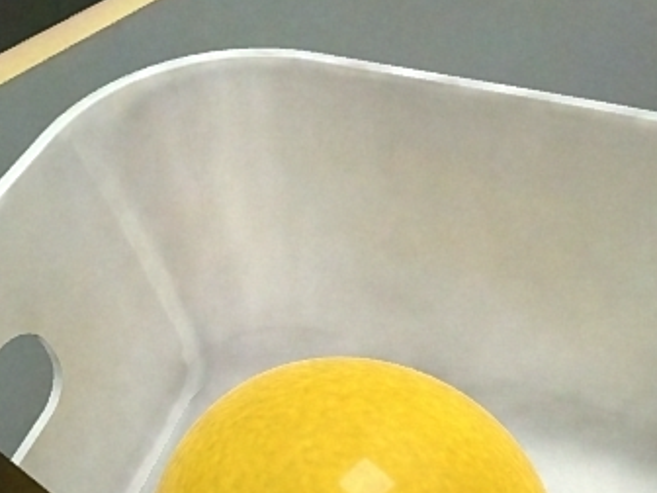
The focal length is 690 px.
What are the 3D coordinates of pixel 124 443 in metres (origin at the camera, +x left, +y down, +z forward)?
(0.050, 0.049, 0.165)

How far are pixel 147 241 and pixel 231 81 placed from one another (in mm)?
40

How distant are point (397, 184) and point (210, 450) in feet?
0.243

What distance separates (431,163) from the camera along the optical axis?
148mm

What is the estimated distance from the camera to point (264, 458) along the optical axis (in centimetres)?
10.0

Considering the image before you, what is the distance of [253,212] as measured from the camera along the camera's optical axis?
0.555 ft

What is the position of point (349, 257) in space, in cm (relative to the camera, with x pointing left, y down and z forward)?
(-0.5, 0.3, 17.3)

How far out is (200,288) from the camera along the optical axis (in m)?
0.178

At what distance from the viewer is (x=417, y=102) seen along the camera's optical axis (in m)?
0.141

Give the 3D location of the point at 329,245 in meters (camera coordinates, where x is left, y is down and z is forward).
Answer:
(0.000, 0.001, 0.173)

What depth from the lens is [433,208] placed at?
155 mm

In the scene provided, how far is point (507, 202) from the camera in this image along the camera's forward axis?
0.148 metres

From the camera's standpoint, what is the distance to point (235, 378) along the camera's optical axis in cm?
19.5

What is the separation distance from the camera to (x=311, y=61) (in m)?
0.143
